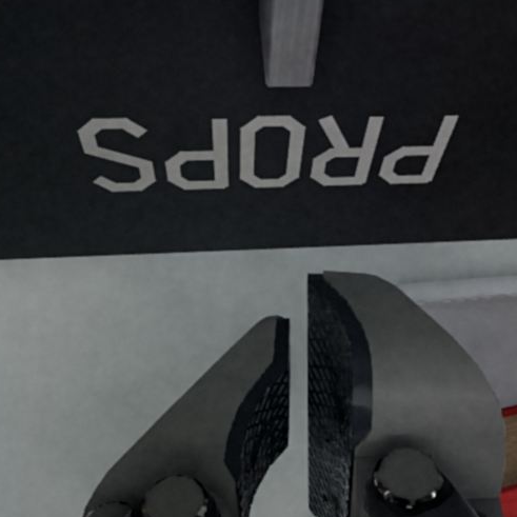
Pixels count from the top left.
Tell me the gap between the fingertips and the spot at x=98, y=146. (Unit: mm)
90 mm
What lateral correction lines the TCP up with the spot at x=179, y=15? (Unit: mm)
28 mm to the left
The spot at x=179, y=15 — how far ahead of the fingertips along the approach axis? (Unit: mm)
57 mm
